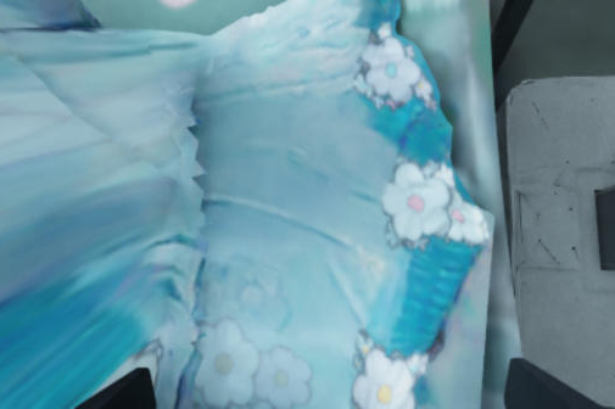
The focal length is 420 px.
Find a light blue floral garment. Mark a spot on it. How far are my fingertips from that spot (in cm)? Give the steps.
Where the fingertips would meet: pixel (328, 381), depth ≈ 10.5 cm
Light blue floral garment: pixel (319, 317), depth ≈ 12.0 cm
Forward = object depth − fingertip depth = 12.0 − 10.5 = 1.5 cm
Right of the fingertips ≈ -0.2 cm
Down from the fingertips ≈ -1.2 cm
Straight-line distance = √(forward² + right² + down²) = √(1.5² + (-0.2)² + (-1.2)²) = 1.9 cm
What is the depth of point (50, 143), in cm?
8.2
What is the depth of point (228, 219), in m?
0.130
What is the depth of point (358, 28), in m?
0.139
